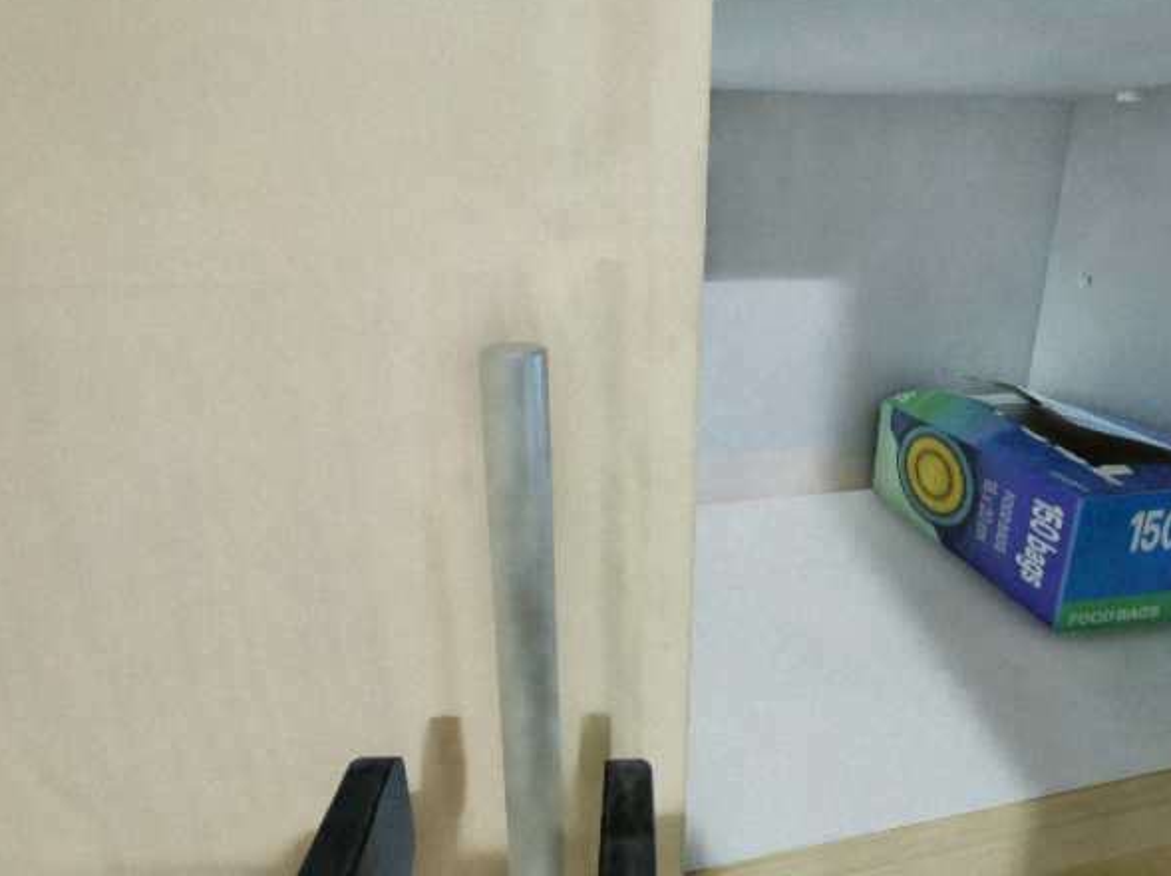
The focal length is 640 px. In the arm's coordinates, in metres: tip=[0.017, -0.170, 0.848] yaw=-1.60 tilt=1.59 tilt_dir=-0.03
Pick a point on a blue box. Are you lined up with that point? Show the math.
Blue box: pixel (1078, 519)
Going straight down, the gripper lands: below the picture
Error right in the picture ≈ 0.248 m
Error up in the picture ≈ 0.217 m
Picture right, in the arm's axes = (cos(yaw), sin(yaw)) = (cos(-1.60), sin(-1.60)) = (-0.029, -1.000)
Picture up, in the arm's axes = (-sin(yaw), cos(yaw)) = (1.000, -0.029)
Move = error right · picture right + error up · picture up = 0.248 · (-0.029, -1.000) + 0.217 · (1.000, -0.029) = (0.210, -0.254) m
New position = tip + move = (0.017, -0.170) + (0.210, -0.254) = (0.227, -0.424) m
Distance to move = √(0.210² + (-0.254)²) = 0.330 m
Lined up (within 0.02 m)? 0.330 ≥ 0.02, so no
